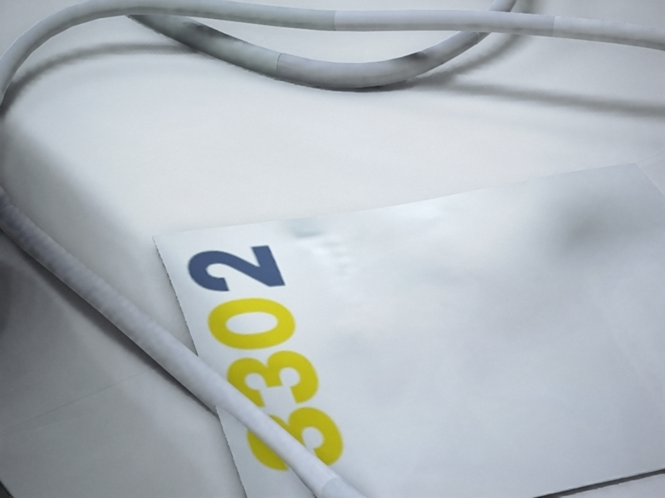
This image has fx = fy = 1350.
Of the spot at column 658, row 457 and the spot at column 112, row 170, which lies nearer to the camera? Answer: the spot at column 658, row 457
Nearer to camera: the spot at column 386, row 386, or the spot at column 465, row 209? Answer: the spot at column 386, row 386
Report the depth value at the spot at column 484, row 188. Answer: approximately 443 millimeters
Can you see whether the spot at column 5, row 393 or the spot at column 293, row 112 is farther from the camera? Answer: the spot at column 293, row 112
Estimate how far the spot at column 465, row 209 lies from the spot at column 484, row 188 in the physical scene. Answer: approximately 17 millimeters
